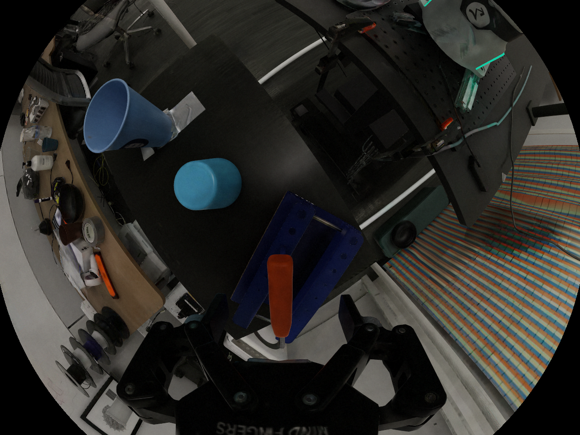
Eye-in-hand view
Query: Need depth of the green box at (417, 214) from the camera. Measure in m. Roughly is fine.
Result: 1.12
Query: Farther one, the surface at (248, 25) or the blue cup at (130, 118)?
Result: surface at (248, 25)
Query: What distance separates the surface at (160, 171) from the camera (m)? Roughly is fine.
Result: 0.29
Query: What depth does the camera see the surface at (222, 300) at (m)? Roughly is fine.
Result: 0.13
